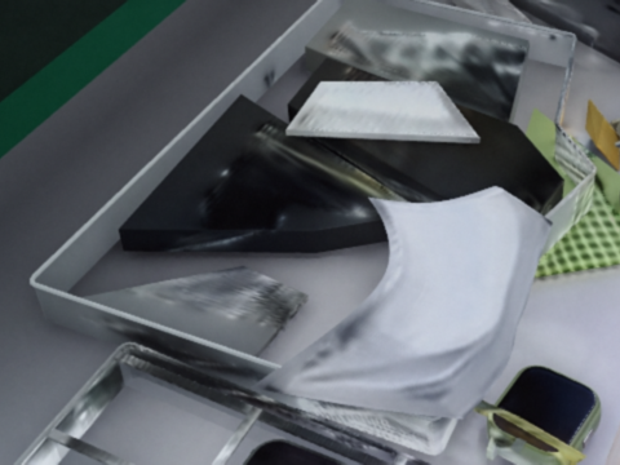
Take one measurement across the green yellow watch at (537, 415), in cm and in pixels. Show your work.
True span ~ 5.3 cm
Edge pixels: (483, 415), (601, 415)
Span in pixels = 601 - 483 = 118 px
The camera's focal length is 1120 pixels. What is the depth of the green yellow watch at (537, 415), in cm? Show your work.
Distance = focal length * true span / span in pixels = 1120 * 5.3 / 118 = 50.3 cm
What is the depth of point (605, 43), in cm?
74.9
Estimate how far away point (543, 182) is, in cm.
60.0
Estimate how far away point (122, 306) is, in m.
0.575
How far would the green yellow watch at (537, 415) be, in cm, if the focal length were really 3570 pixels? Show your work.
Distance = focal length * true span / span in pixels = 3570 * 5.3 / 118 = 160.3 cm
